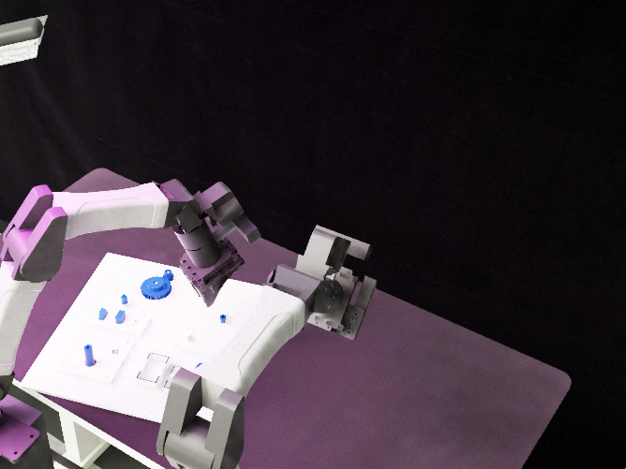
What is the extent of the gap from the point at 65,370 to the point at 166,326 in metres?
0.21

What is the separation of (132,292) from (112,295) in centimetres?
4.0

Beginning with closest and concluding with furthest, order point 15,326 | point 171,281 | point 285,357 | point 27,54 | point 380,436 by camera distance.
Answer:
point 27,54 → point 15,326 → point 380,436 → point 285,357 → point 171,281

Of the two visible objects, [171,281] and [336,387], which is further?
[171,281]

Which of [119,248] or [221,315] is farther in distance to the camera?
[119,248]

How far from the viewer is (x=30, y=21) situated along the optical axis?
1.19 m

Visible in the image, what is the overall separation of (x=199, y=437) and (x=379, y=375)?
2.144 ft

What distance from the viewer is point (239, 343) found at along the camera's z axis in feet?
3.62

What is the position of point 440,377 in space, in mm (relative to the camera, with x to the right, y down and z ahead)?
(241, 271, 1665)

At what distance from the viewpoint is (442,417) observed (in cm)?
159.4

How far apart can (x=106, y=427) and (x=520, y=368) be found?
2.566 ft

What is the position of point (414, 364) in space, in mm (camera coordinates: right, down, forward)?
(194, 249, 1686)

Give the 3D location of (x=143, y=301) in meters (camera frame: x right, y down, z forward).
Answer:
(-0.342, 0.137, 1.762)

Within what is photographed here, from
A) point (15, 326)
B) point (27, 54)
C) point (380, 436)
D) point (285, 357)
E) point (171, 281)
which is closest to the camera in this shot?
point (27, 54)

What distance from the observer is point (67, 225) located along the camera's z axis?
4.372ft

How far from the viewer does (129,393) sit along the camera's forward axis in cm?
158.1

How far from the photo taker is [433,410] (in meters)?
1.60

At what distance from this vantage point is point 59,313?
1.73 meters

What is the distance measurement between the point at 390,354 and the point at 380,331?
61mm

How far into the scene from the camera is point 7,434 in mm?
1504

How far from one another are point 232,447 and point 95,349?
2.178ft

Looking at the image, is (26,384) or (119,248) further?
(119,248)

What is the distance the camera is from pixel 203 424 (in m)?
1.08
